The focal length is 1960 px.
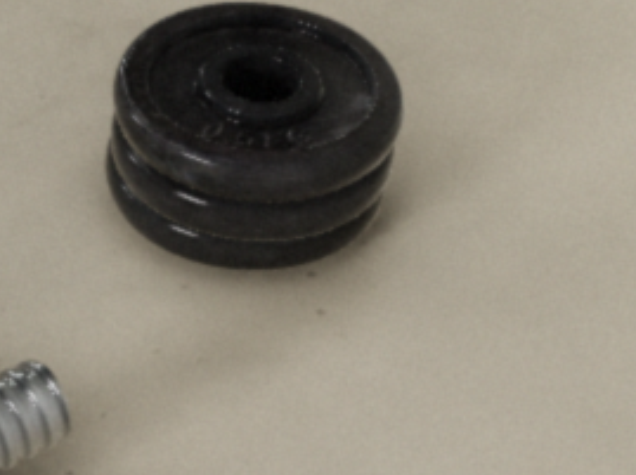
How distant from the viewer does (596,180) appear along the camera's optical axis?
2.227 feet

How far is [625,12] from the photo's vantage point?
76.2 cm

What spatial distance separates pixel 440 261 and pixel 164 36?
117mm

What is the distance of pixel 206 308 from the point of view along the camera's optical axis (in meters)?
0.612

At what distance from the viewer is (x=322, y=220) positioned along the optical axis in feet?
2.013

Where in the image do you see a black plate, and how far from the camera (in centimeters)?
[235, 53], 63.9 centimeters

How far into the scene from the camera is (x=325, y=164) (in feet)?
1.972

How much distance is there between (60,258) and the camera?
623mm

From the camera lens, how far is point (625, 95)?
2.360 ft

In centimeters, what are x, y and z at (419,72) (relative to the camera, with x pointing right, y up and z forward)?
(3.7, 6.1, 71.8)

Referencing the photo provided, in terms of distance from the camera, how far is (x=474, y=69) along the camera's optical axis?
72.3 centimetres

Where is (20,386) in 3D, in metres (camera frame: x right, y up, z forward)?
(-0.079, -0.039, 0.527)
